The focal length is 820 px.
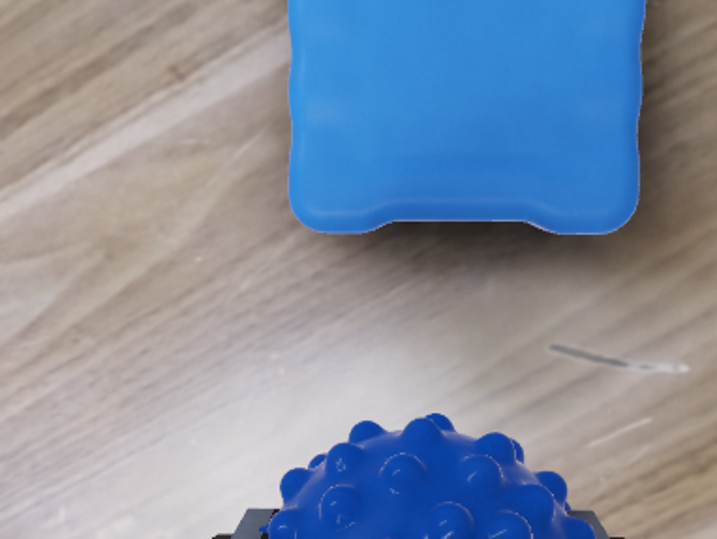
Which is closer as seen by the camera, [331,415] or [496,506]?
[496,506]

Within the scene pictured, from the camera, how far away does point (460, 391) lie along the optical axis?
0.753ft

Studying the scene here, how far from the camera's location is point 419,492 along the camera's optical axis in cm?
12.2

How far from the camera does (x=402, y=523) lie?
0.119 m

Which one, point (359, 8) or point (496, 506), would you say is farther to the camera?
point (359, 8)

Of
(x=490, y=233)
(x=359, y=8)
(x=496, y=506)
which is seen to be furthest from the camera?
(x=490, y=233)

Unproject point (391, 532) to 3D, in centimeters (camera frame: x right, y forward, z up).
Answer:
(0.5, 11.8, -3.8)

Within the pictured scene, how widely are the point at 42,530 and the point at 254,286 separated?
0.323 ft

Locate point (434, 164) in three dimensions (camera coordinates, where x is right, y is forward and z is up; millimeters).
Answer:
(19, 202, 26)

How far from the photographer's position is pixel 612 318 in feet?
0.736

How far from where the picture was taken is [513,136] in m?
0.200

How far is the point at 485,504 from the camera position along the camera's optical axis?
0.401ft

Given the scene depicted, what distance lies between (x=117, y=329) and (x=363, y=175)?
88 mm

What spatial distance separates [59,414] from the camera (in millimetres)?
240

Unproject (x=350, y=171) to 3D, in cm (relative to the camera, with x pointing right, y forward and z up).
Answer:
(-0.2, 20.4, 2.4)

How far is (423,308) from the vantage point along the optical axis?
9.00 inches

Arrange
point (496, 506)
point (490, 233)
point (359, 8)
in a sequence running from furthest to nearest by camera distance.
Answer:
1. point (490, 233)
2. point (359, 8)
3. point (496, 506)

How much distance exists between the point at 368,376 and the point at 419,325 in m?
0.020

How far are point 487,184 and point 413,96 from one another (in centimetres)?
2.8

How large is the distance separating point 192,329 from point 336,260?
46 mm

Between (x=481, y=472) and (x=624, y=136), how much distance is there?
0.352ft

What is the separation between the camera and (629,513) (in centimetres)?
22.8

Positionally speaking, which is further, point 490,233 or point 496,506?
point 490,233
